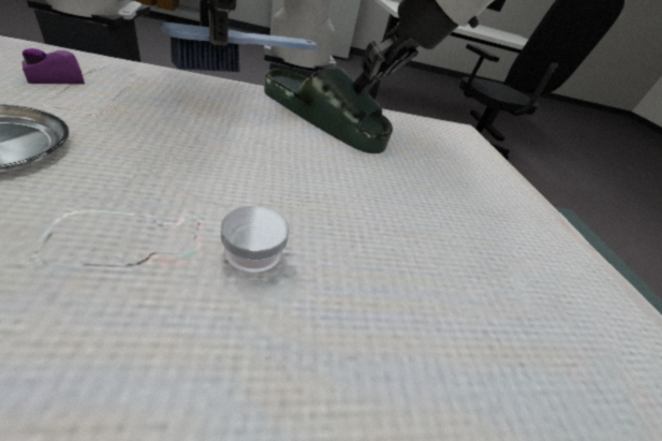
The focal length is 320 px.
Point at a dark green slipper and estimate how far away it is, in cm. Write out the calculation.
Position in the image: (323, 100)
Edges: (316, 126), (347, 74)
Size in the image = sqrt((347 - 316)^2 + (126 - 74)^2) = 61 px
Actual size ≈ 10.0 cm
Depth = focal length * actual size / size in the image = 320 * 10.0 / 61 = 52.5 cm
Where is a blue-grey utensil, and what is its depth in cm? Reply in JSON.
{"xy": [205, 57], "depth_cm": 43.0}
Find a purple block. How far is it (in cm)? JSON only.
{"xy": [50, 63], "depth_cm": 45.3}
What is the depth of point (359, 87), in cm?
51.0
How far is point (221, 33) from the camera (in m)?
0.409
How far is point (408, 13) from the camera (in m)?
0.403
